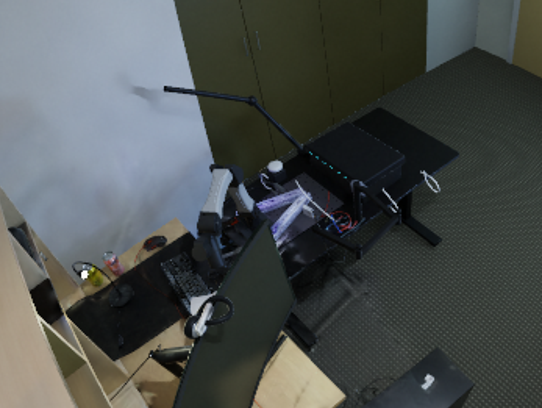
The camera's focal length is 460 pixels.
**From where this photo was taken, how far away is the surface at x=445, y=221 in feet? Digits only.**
9.4

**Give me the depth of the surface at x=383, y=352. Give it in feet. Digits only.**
7.6

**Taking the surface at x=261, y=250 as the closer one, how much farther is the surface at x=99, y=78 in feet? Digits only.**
2.1

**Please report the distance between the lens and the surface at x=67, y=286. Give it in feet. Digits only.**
6.5

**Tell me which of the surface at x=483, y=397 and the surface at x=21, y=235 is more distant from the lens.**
surface at x=483, y=397

